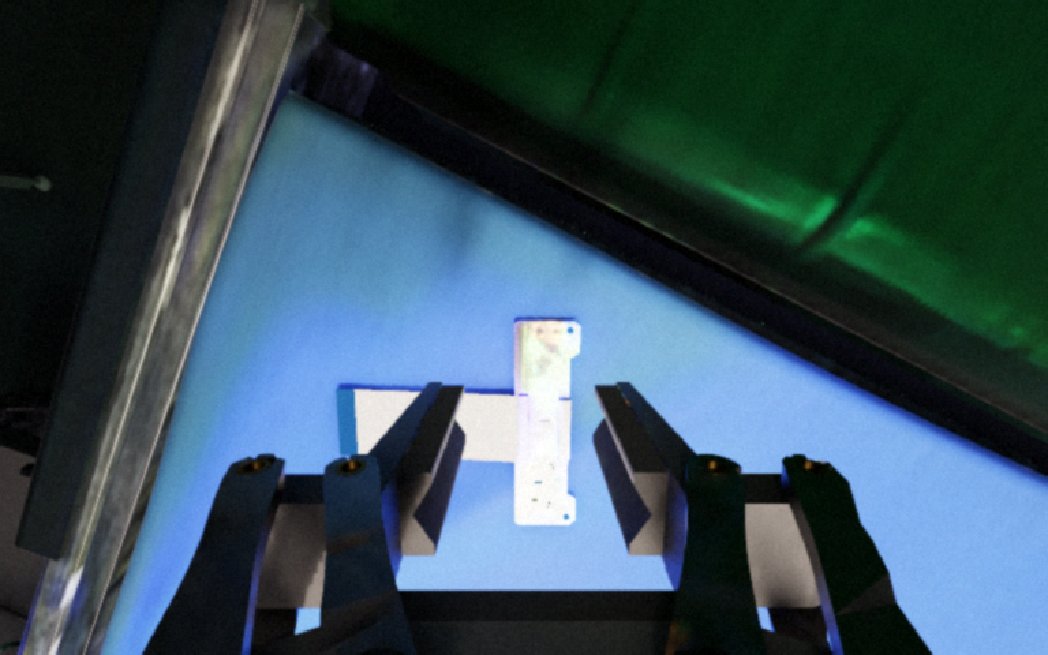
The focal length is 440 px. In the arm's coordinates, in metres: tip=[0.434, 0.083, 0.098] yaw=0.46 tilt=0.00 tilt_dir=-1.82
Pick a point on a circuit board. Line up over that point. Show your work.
Circuit board: pixel (523, 435)
Spot straight below the gripper: (528, 355)
Offset right in the picture ≈ -0.002 m
Offset up in the picture ≈ -0.042 m
Picture right, in the arm's axes = (cos(yaw), sin(yaw)) = (cos(0.46), sin(0.46)) = (0.896, 0.444)
Picture up, in the arm's axes = (-sin(yaw), cos(yaw)) = (-0.444, 0.896)
Move = offset right × picture right + offset up × picture up = -0.002 × (0.896, 0.444) + (-0.042) × (-0.444, 0.896) = (0.017, -0.039) m
Goal = tip + move = (0.434, 0.083) + (0.017, -0.039) = (0.451, 0.044) m
Length of the move = √(0.017² + (-0.039)²) = 0.043 m
Lined up to begin with (within 0.02 m)? 0.043 ≥ 0.02, so no
